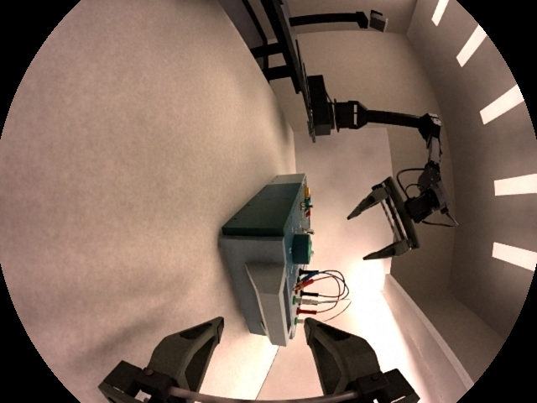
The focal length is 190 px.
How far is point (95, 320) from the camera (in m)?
0.07
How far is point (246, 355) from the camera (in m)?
0.26
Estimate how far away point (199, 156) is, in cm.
19.1
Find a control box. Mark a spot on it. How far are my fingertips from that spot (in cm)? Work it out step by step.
Where the fingertips would meet: at (264, 324), depth ≈ 14.0 cm
Control box: at (284, 212), depth ≈ 24.0 cm
Forward = object depth - fingertip depth = 24.0 - 14.0 = 10.0 cm
Right of the fingertips ≈ 2.4 cm
Down from the fingertips ≈ -9.1 cm
Distance = √(forward² + right² + down²) = √(10.0² + 2.4² + (-9.1)²) = 13.7 cm
